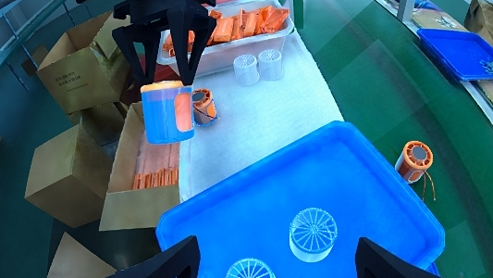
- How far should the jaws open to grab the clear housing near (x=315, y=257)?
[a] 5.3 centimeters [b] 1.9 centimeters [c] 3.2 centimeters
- a
